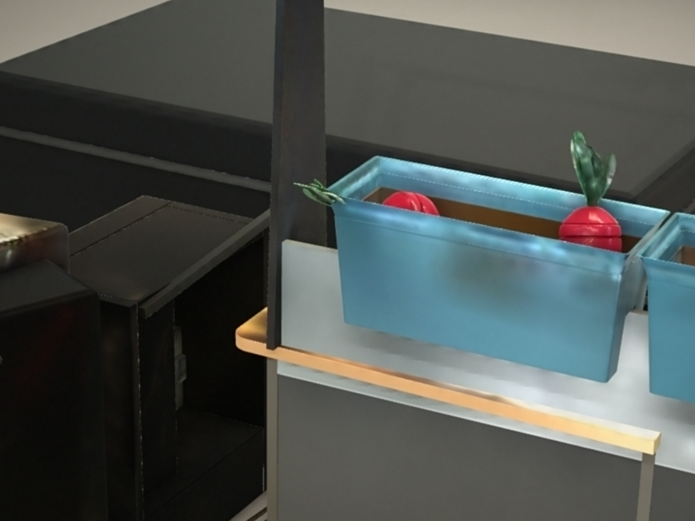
- what depth is the red radish toy at (605,231) at
Measure in centimetres.
- about 142 centimeters
- What's the distance to the point at (593,451) from the camera position, in centimetres?
- about 149 centimeters
- Let me know the depth of the point at (205,477). Measure in centimetres.
- about 233 centimeters
- how far away is the point at (503,415) from the camera in this shot
Measure in centimetres.
- about 150 centimeters
- Judging from the image, how far is the point at (355,90) from the red radish toy at (605,231), in centimetres?
- about 141 centimeters
